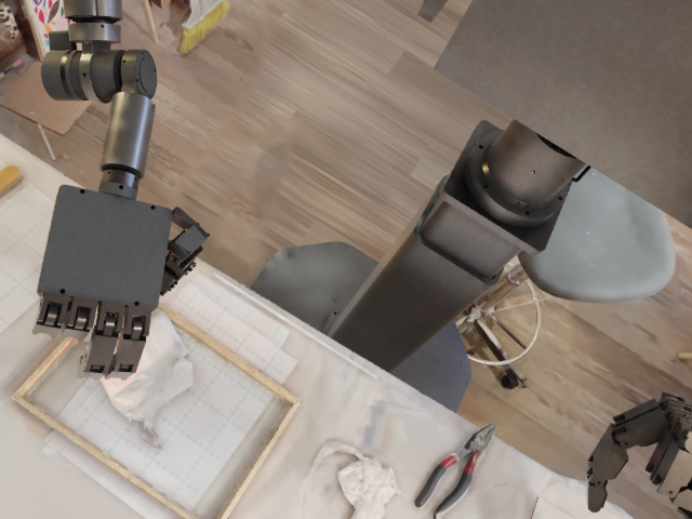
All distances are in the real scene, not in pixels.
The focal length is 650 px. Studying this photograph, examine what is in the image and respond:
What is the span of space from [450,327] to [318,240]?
0.66m

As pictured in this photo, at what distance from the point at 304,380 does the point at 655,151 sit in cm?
55.8

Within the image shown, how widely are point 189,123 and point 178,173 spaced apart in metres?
0.21

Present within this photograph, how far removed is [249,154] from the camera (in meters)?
2.21

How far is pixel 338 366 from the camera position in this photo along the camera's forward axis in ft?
3.24

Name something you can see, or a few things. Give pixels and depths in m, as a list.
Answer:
- crumpled tissue (364,476): 0.914 m
- grid paper sheet (254,319): 0.979 m

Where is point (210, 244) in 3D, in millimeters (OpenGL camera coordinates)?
(-420, 45, -2015)

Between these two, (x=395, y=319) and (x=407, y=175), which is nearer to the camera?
(x=395, y=319)

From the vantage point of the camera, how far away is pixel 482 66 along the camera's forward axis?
0.66 meters

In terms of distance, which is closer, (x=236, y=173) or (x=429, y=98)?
(x=236, y=173)

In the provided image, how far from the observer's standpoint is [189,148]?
7.057ft

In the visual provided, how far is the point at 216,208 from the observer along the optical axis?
2.08 metres

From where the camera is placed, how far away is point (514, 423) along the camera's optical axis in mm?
2042

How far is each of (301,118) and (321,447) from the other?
1622 mm

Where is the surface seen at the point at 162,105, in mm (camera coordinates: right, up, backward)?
(-619, 520, -2197)

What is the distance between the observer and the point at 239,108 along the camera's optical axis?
89.95 inches

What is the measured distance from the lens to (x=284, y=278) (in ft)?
5.11

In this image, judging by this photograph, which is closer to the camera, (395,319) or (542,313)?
(395,319)
